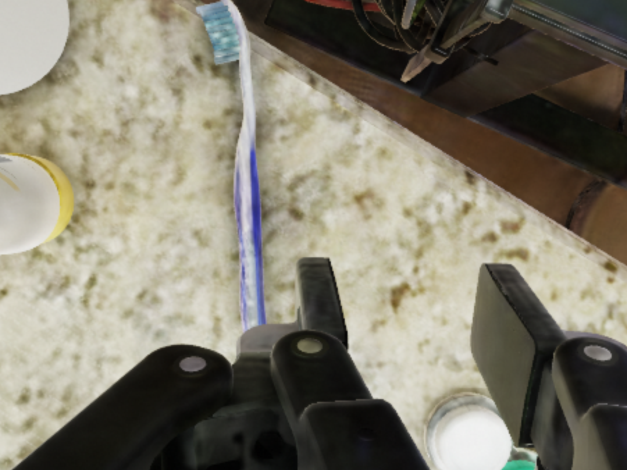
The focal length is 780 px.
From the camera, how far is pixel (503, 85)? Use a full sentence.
From the viewpoint of this photo, pixel (503, 85) is 0.902 meters away.
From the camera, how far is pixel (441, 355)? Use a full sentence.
From the viewpoint of this photo, pixel (441, 355) is 0.339 meters away.
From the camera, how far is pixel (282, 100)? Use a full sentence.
From the viewpoint of this photo, pixel (282, 100) is 0.329 meters away.
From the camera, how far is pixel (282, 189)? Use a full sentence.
From the viewpoint of this photo, pixel (282, 189) is 0.331 meters away.
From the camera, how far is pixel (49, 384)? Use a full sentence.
From the viewpoint of this photo, pixel (49, 384) is 0.329 meters away.
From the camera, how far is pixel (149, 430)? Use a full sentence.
From the viewpoint of this photo, pixel (149, 430) is 0.102 meters away.
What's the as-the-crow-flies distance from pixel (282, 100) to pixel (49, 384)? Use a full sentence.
As the crow flies, pixel (282, 100) to pixel (49, 384) is 0.158 meters.
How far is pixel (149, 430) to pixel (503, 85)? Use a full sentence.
Pixel (149, 430) and pixel (503, 85) are 0.856 meters apart.
